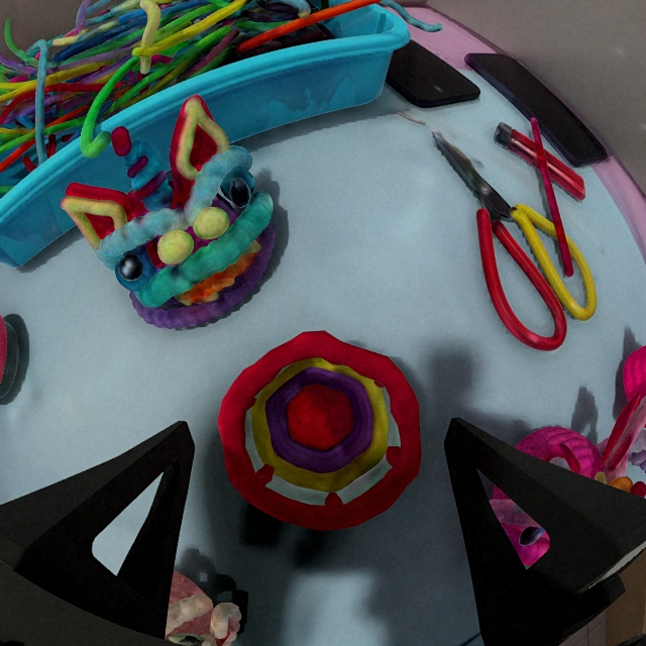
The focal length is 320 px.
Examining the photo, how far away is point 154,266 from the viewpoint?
13.2 centimetres

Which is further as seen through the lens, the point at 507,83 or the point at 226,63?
the point at 507,83

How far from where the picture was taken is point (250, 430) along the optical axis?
0.116 m

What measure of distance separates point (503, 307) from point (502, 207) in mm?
71

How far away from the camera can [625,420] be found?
88mm

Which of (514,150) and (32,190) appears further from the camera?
(514,150)

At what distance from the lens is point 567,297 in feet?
0.506

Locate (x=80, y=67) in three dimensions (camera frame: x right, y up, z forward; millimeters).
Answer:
(-175, 184, 124)

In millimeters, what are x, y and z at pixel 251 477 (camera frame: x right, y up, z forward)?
(-26, -56, 102)

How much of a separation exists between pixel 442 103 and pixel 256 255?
20.1 centimetres

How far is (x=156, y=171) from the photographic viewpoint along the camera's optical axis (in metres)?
0.111

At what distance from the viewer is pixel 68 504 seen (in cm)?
4.2

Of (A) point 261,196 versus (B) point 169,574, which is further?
(A) point 261,196

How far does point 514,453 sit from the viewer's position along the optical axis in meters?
0.068

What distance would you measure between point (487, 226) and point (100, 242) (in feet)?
0.701

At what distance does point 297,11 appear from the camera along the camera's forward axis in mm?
183

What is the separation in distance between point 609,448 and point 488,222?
142mm

